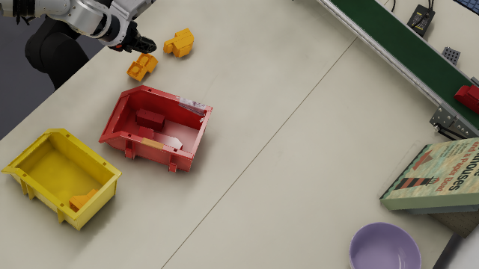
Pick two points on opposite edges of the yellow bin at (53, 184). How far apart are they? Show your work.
Physical size: about 17.9 cm
Opposite edges: (27, 147), (102, 206)
Size in pixels = sqrt((102 - 27)^2 + (206 - 147)^2) = 95 px
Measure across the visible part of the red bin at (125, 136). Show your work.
Physical size: about 13.1 cm
Opposite edges: (144, 158), (166, 92)
Size in pixels = sqrt((166 - 144)^2 + (158 - 92)^2) = 70 px
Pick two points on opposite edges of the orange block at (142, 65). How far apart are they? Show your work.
Physical size: about 6.3 cm
Opposite edges: (131, 77), (153, 56)
Size in pixels = sqrt((153 - 131)^2 + (77 - 56)^2) = 30 px
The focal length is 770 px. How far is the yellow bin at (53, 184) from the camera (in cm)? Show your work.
Depth = focal length * physical size / size in pixels = 770 * 17.9 / 95 = 145.1 cm
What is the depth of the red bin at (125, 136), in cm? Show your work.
Depth = focal length * physical size / size in pixels = 770 * 13.1 / 70 = 144.1 cm
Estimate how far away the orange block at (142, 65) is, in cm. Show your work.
Depth = focal length * physical size / size in pixels = 770 * 6.3 / 30 = 161.7 cm
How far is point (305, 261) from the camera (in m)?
1.405
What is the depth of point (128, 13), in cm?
134.6
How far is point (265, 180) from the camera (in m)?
1.481
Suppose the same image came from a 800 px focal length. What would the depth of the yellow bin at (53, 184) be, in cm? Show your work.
Depth = focal length * physical size / size in pixels = 800 * 17.9 / 95 = 150.7 cm
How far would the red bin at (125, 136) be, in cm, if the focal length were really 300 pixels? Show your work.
Depth = focal length * physical size / size in pixels = 300 * 13.1 / 70 = 56.1 cm
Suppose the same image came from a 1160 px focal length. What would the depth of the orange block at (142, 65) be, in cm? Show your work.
Depth = focal length * physical size / size in pixels = 1160 * 6.3 / 30 = 243.6 cm
